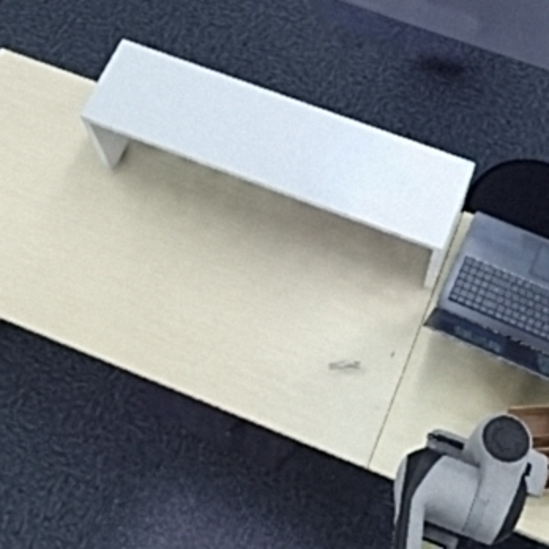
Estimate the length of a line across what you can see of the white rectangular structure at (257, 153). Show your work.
Physical size ≈ 80.0 cm
Endpoints: (93, 92), (454, 228)
Size in the image = √((454 − 93)² + (228 − 92)²) = 386 px
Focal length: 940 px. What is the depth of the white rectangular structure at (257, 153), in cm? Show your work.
Depth = focal length × physical size ÷ size in the image = 940 × 80.0 ÷ 386 = 194.8 cm
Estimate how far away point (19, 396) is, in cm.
271.1
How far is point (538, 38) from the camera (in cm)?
319.3
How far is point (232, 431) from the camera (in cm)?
266.4
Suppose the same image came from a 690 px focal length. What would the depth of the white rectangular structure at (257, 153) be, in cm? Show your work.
Depth = focal length × physical size ÷ size in the image = 690 × 80.0 ÷ 386 = 143.0 cm
